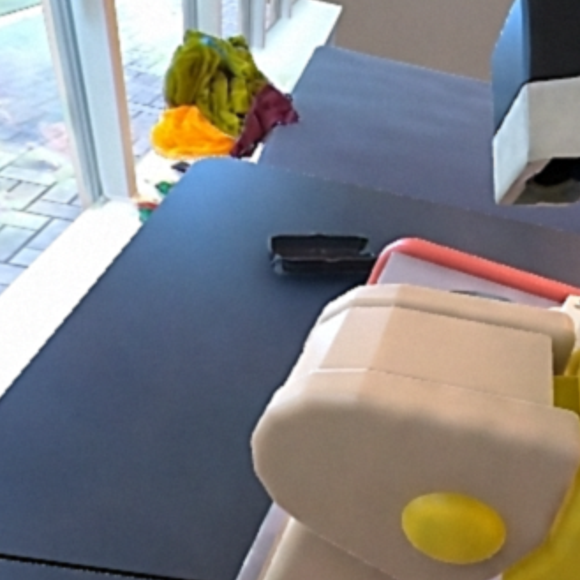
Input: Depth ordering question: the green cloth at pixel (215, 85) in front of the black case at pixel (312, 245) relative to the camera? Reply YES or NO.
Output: NO.
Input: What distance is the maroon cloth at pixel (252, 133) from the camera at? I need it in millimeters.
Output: About 1740 mm.
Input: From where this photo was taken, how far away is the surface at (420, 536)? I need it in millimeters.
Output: About 64 mm.
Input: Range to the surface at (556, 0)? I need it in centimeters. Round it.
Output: About 14 cm.
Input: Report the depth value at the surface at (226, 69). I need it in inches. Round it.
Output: About 71 in.
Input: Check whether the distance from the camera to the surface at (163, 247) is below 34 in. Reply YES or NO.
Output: YES.
